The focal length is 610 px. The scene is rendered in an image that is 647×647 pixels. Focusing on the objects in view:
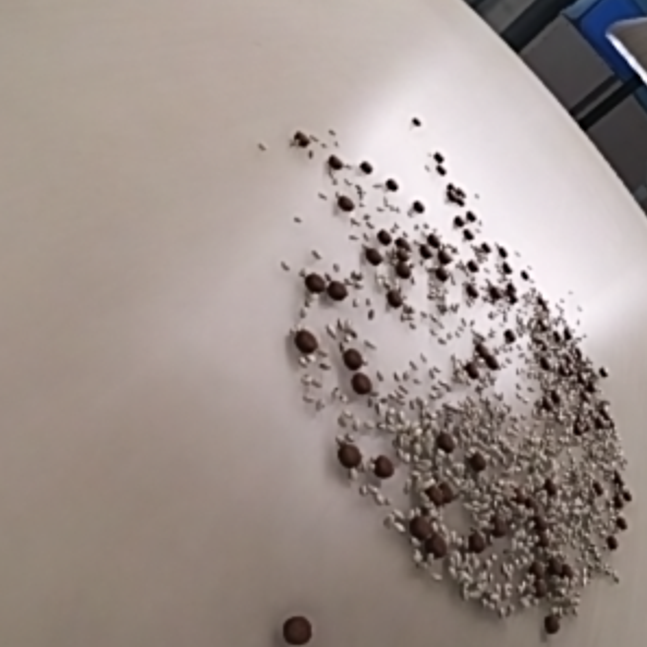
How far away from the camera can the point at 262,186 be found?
0.226 metres

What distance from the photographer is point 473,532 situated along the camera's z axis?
0.659 feet

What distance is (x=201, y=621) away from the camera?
0.122 meters

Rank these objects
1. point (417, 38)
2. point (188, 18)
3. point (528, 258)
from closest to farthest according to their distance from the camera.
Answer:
point (188, 18) → point (528, 258) → point (417, 38)

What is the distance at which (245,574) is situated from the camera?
0.447ft

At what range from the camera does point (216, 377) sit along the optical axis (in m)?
0.163

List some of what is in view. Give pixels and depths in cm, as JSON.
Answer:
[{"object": "rice grains", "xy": [428, 447], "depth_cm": 20.2}]

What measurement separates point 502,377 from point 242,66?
0.617 ft

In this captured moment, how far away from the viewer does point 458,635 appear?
171mm

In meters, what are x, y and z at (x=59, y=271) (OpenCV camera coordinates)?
(-0.068, -0.015, 0.147)

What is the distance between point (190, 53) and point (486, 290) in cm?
18.3

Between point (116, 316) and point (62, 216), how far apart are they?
0.035 m

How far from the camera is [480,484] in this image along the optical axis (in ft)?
0.701

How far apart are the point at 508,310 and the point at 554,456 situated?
0.265ft

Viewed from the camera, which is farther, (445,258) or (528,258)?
(528,258)

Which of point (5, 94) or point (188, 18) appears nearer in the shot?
point (5, 94)

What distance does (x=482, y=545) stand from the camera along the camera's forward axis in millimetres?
193

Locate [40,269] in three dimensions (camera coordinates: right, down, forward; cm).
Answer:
(-7.2, -1.5, 14.4)
